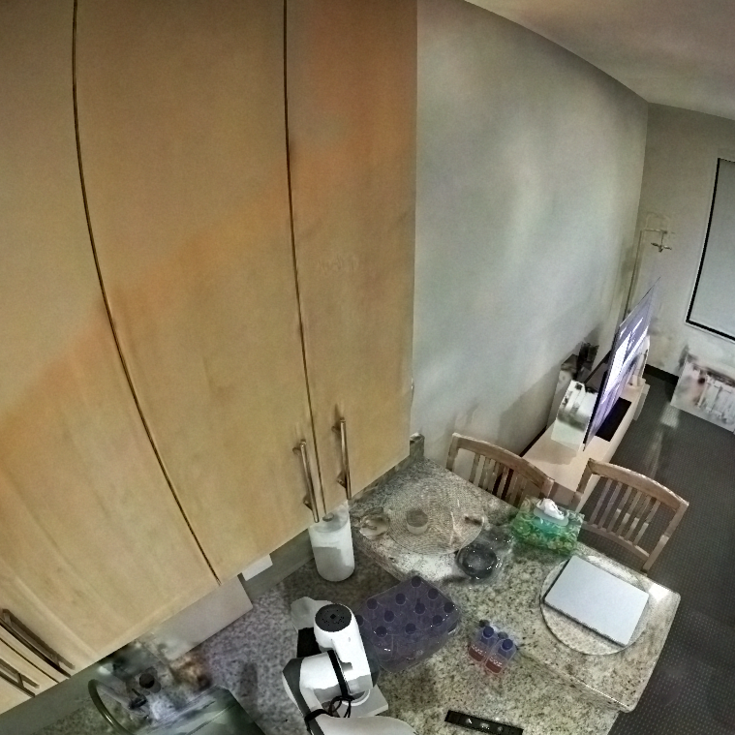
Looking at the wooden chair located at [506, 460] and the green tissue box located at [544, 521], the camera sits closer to the green tissue box.
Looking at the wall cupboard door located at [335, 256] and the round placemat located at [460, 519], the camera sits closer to the wall cupboard door.
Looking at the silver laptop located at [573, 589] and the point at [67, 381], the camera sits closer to the point at [67, 381].
